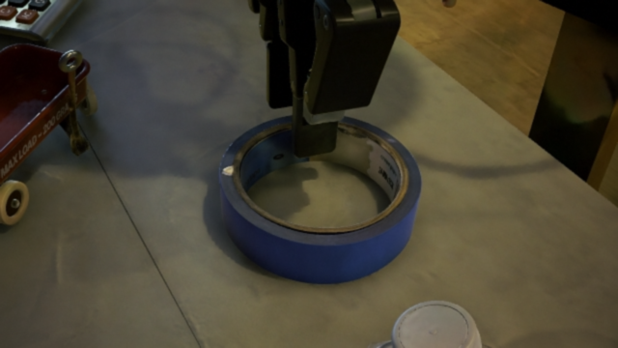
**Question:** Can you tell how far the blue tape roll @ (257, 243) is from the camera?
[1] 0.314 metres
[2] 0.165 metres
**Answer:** [1]

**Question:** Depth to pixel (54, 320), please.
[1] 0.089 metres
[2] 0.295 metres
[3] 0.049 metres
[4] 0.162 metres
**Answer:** [2]

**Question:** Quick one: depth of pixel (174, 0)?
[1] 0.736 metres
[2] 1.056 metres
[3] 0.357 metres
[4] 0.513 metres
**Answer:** [4]

